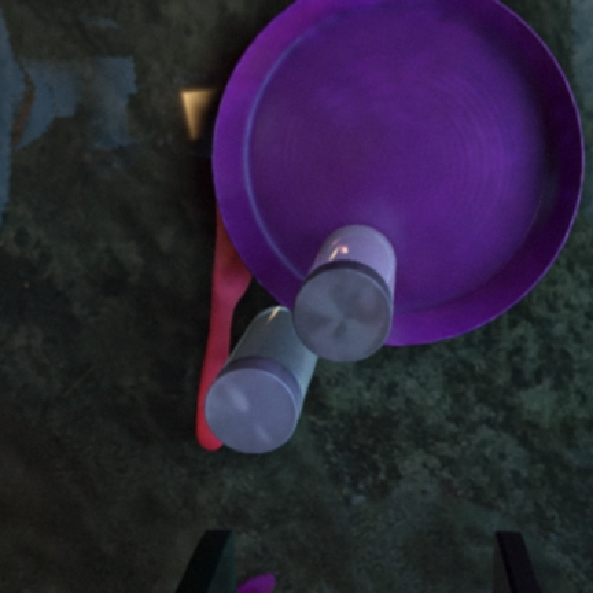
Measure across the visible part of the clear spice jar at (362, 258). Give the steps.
Physical size ~ 3.8 cm
Edge pixels: (321, 247), (395, 267)
Apparent size = sqrt((395 - 321)**2 + (267 - 247)**2) = 77 px
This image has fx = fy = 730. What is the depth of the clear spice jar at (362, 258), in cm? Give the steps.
Distance from the camera = focal length * physical size / apparent size = 730 * 3.8 / 77 = 36.0 cm
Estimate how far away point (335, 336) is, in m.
0.314
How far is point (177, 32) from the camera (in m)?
0.369
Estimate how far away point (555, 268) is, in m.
0.399
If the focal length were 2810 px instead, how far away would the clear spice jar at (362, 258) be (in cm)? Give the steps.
Distance from the camera = focal length * physical size / apparent size = 2810 * 3.8 / 77 = 138.7 cm
